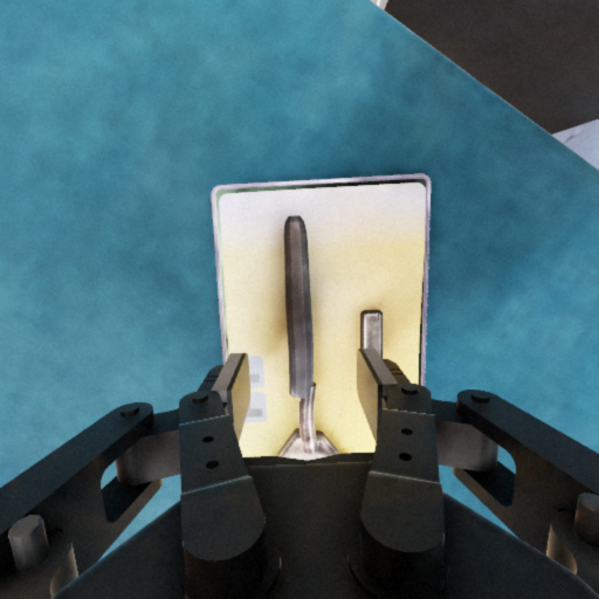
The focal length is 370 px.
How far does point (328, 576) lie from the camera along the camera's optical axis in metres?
0.055

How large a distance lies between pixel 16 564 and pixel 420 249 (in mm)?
159

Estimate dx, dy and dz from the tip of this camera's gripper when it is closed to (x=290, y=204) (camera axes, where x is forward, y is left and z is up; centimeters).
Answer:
(0.9, 0.5, 7.3)

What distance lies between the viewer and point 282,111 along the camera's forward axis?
0.156 metres

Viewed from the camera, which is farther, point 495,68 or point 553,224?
point 495,68

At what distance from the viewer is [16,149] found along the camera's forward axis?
0.515 ft

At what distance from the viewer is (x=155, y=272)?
169 mm

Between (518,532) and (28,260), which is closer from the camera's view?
(518,532)

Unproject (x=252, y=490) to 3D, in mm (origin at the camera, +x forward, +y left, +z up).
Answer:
(61, 8, -32)

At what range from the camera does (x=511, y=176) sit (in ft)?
0.537

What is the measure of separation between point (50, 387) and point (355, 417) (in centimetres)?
15.0

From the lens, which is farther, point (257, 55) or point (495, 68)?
point (495, 68)

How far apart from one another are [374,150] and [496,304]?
9.3cm

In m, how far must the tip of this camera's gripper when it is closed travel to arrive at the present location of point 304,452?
0.048

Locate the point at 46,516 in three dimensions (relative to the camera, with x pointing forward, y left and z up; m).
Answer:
(0.072, 0.049, -0.042)

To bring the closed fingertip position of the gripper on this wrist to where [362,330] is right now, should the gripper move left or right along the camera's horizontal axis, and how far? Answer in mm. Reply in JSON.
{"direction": "right", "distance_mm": 27}

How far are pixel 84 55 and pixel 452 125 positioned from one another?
15.6cm

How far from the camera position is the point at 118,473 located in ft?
0.335

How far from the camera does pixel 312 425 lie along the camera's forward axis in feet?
0.562

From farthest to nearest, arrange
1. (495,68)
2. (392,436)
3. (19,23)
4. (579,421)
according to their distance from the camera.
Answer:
(495,68) → (579,421) → (19,23) → (392,436)

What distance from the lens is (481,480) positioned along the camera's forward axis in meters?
0.099

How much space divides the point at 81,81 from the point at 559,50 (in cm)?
22.9

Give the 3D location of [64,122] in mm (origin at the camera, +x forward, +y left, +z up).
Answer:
(155, 99, 75)

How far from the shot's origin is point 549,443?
8.2cm

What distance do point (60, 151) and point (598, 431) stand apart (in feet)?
0.958

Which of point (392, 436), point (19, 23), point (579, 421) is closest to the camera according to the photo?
point (392, 436)

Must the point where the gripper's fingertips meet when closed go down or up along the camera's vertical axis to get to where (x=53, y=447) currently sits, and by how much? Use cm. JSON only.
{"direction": "down", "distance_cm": 4.4}
